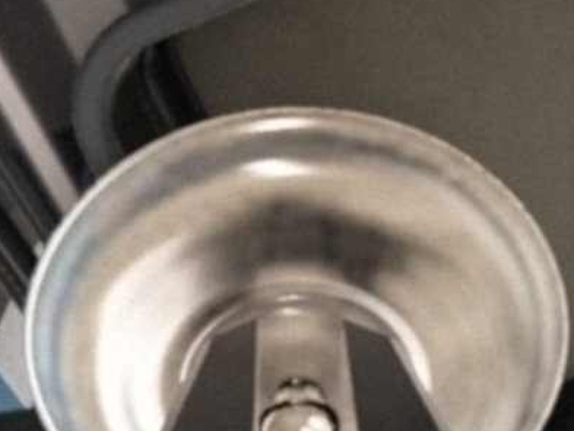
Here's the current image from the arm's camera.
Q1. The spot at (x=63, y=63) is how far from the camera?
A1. 15.4 cm

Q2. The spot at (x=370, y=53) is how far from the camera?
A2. 19.0 cm

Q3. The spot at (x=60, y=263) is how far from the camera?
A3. 14.8 cm

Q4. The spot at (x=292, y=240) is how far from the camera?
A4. 13.9 cm

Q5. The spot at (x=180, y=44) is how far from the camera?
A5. 18.9 cm

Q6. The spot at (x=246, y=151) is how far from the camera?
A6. 13.7 cm

